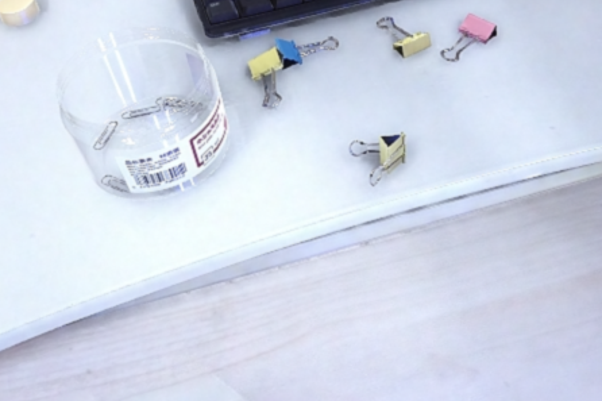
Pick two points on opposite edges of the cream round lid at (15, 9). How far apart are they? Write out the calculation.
True size ≈ 3.2 cm
Edges: (0, 17), (34, 0)
Size in the image = √((34 − 0)² + (17 − 0)²) = 38 px
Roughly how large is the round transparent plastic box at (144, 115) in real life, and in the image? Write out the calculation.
True size ≈ 11.8 cm
Edges: (116, 31), (171, 195)
Size in the image = √((171 − 116)² + (195 − 31)²) = 173 px
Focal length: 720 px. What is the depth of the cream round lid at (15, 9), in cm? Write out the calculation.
Distance = focal length × true size ÷ size in the image = 720 × 3.2 ÷ 38 = 60.6 cm
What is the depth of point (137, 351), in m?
0.468
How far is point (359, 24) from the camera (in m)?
0.582
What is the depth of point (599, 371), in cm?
43.6
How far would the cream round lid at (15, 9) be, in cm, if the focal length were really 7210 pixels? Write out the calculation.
Distance = focal length × true size ÷ size in the image = 7210 × 3.2 ÷ 38 = 607.2 cm
